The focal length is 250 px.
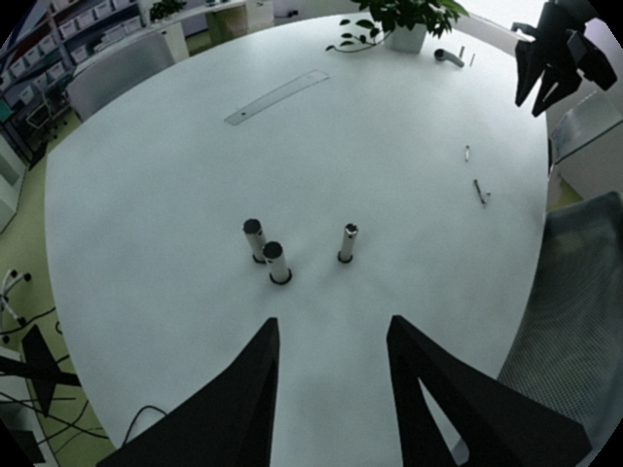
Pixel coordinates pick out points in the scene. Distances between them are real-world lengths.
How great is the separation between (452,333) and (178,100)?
2.377ft

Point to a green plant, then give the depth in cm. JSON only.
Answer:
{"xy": [398, 34], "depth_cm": 61.7}

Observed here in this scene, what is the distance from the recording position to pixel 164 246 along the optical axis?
29.7cm

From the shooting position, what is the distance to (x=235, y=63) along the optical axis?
616mm

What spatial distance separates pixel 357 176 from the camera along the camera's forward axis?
0.352 metres

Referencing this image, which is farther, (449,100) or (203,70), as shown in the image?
(203,70)

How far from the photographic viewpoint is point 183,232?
0.308 metres

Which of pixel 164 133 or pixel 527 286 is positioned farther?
pixel 164 133

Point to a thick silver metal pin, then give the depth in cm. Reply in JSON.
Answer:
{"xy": [274, 257], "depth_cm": 21.7}

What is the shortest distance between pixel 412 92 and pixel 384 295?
50.0 centimetres

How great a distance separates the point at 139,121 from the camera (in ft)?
1.568

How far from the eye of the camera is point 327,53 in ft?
2.097

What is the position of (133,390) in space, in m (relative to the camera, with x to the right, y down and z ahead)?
(-0.208, 0.184, 0.198)

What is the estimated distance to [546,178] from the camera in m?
0.369

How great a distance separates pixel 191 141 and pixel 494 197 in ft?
1.796

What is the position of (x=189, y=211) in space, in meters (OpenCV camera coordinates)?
(-0.174, -0.031, 0.325)

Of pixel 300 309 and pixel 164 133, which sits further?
pixel 164 133

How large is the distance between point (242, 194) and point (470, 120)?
523mm

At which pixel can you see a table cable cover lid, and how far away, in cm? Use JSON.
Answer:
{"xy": [313, 75], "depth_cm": 53.6}

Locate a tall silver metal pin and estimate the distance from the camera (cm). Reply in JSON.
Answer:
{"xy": [252, 233], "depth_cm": 22.9}

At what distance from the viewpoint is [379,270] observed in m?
0.277
